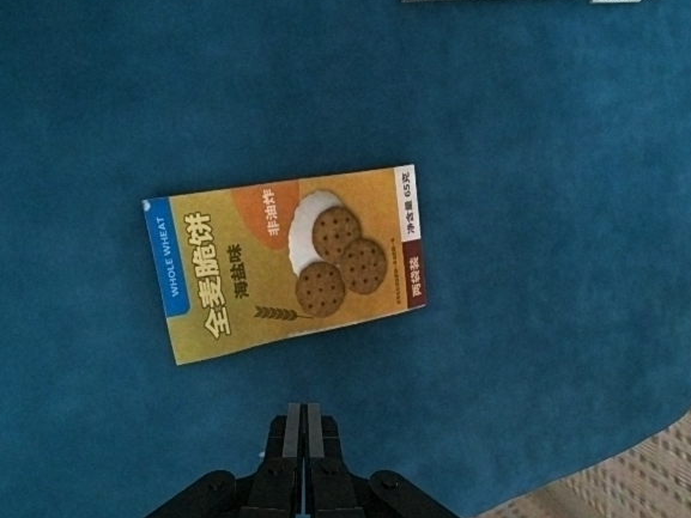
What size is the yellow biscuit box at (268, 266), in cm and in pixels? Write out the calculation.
Actual size ≈ 15.0 cm
Edges: (159, 282), (421, 246)
Size in the image = √((421 − 159)² + (282 − 246)²) = 264 px
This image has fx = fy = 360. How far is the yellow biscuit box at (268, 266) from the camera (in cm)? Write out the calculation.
Distance = focal length × actual size ÷ size in the image = 360 × 15.0 ÷ 264 = 20.5 cm
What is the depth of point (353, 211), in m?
0.206
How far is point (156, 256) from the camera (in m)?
0.183
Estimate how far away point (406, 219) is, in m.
0.215
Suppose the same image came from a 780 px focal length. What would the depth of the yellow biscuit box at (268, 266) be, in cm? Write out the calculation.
Distance = focal length × actual size ÷ size in the image = 780 × 15.0 ÷ 264 = 44.3 cm
